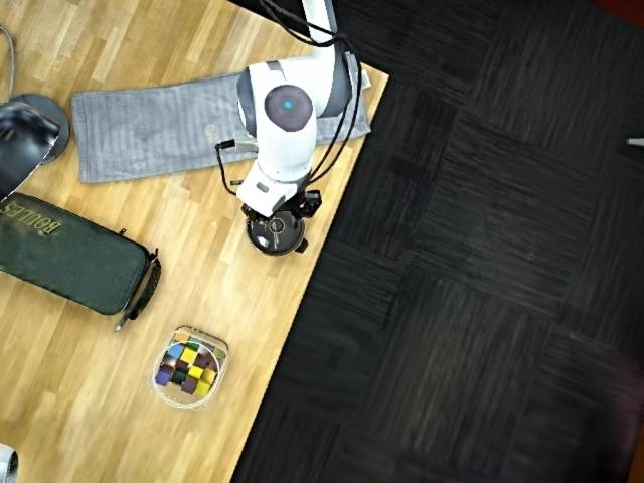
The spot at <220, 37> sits 4 feet from the camera.
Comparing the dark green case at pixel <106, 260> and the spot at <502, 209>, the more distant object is the spot at <502, 209>.
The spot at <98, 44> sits 4 feet from the camera.
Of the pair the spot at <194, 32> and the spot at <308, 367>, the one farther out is the spot at <308, 367>.
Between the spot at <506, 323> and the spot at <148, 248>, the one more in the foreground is the spot at <148, 248>.
